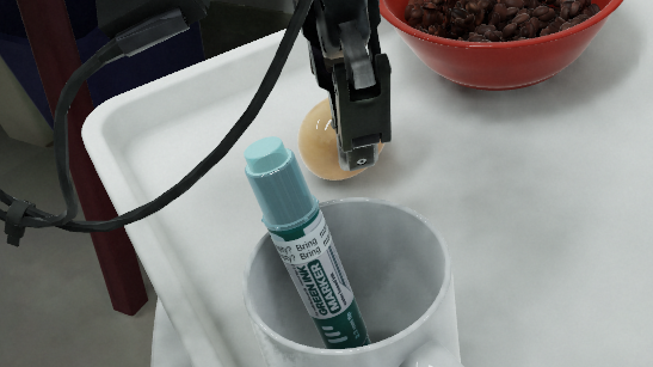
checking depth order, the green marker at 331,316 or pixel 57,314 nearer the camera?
green marker at 331,316
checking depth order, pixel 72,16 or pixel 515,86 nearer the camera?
pixel 515,86
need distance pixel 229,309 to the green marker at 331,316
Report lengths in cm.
11.2
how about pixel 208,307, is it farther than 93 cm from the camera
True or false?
False.
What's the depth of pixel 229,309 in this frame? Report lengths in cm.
46.6
